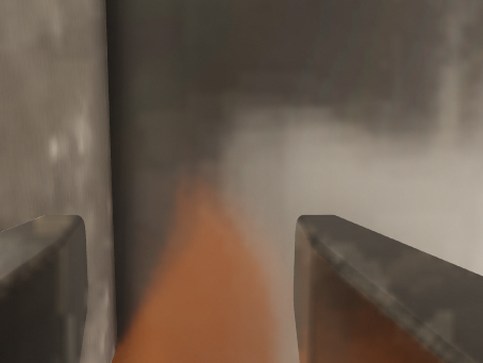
Is point (131,36) to the gripper's left or to its right?
Left
Going 15 cm along the direction the fingers point: short of point (131,36) still? (yes/no)
No
